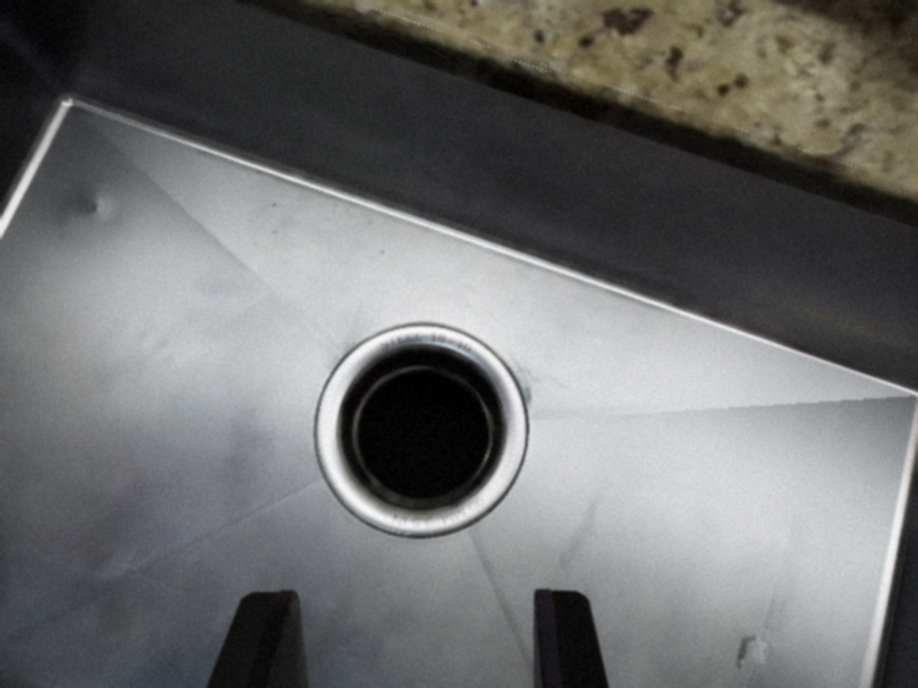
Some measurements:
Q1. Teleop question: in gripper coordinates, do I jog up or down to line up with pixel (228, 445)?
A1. down

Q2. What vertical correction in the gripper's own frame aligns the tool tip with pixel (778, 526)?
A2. 0.162 m down

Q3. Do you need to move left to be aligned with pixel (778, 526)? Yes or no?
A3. no

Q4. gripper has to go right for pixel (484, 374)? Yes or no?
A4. yes

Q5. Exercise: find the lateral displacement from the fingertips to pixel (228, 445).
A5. 0.118 m to the left

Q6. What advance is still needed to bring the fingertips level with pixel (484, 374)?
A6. around 0.273 m

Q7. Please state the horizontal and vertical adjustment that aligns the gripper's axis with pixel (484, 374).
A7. 0.019 m to the right, 0.097 m down

